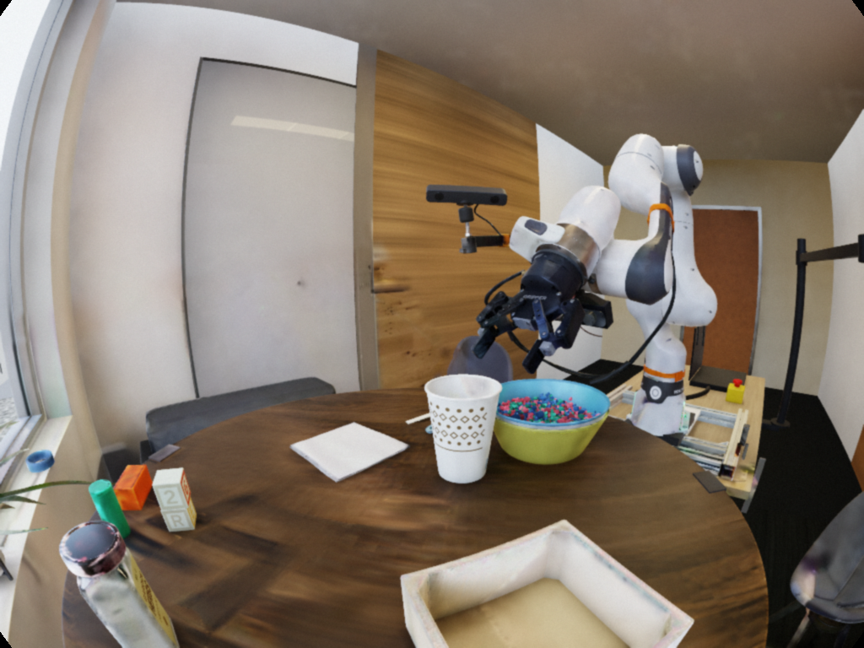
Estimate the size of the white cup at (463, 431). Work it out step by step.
Physical size: about 13.4 cm
Opposite edges: (463, 374), (463, 483)
Size in the image = 483 - 374 = 109 px
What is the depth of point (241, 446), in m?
0.47
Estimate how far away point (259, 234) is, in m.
1.62
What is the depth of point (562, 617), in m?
0.19
